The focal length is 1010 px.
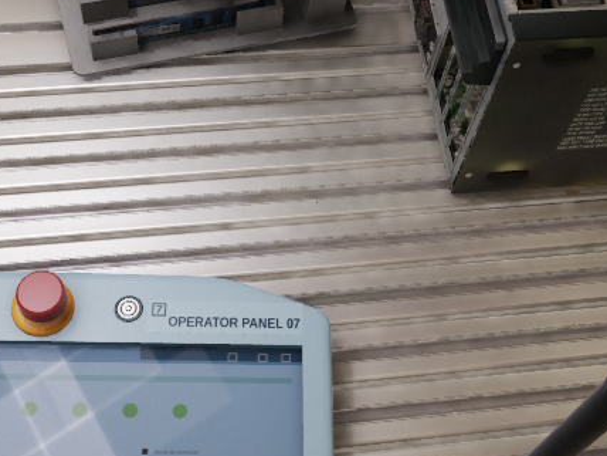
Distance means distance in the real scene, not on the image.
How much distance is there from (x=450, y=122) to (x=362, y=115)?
0.212 feet

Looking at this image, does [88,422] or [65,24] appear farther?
[65,24]

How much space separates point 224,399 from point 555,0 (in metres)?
0.405

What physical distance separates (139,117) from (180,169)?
2.09 inches

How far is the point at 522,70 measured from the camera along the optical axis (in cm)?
58.6

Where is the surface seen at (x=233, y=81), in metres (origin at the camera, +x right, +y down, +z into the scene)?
(-0.052, -0.109, 0.746)

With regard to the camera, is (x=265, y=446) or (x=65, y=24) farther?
(x=65, y=24)

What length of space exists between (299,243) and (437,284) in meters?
0.098

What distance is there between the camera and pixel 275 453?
0.585 meters

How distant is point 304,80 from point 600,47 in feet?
0.794

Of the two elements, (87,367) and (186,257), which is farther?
(186,257)

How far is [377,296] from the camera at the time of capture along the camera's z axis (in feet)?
2.250

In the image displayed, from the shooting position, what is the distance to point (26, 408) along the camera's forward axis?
0.588 meters

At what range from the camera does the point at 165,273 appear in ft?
2.185

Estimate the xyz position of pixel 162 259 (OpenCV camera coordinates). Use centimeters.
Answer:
(-9.6, 2.1, 68.5)

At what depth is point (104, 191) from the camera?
692 millimetres

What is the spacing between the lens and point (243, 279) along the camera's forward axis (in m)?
0.672

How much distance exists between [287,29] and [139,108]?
127mm

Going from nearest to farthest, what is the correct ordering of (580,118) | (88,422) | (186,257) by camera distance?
(88,422) → (580,118) → (186,257)

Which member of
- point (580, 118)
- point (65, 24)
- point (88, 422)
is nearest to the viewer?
point (88, 422)

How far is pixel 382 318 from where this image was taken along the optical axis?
26.19 inches

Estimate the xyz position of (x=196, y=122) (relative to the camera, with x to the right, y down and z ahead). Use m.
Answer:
(-0.077, -0.076, 0.723)

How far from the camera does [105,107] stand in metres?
0.725
